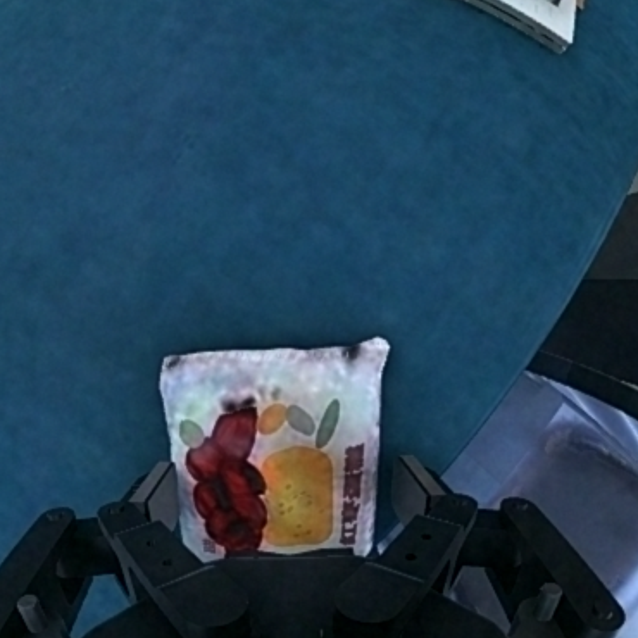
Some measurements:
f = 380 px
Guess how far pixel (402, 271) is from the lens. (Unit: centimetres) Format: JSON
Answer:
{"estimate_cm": 15.5}
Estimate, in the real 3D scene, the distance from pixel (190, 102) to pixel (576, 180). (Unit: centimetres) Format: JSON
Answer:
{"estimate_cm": 18.3}
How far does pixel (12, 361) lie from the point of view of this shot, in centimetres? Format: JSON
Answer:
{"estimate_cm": 14.9}
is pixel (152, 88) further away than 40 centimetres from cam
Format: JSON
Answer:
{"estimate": false}
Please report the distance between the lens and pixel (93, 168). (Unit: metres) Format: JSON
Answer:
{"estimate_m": 0.148}
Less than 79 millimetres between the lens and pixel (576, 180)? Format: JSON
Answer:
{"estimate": false}
